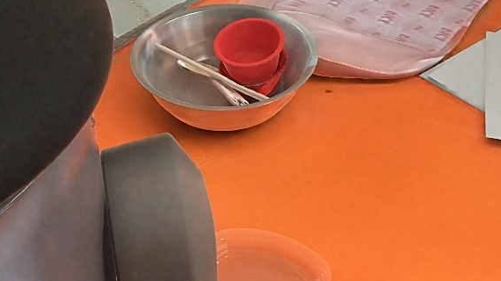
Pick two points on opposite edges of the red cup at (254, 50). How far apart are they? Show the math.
True size ≈ 8.7 cm
Opposite edges: (213, 50), (281, 50)
Apparent size = 281 - 213 = 68 px
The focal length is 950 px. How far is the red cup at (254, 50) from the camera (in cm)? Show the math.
Distance = focal length · true size / apparent size = 950 · 8.7 / 68 = 121.5 cm
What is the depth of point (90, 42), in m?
0.50
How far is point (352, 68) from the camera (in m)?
1.25
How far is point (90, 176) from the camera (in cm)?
56.5
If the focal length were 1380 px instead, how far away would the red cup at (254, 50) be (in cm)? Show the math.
Distance = focal length · true size / apparent size = 1380 · 8.7 / 68 = 176.6 cm
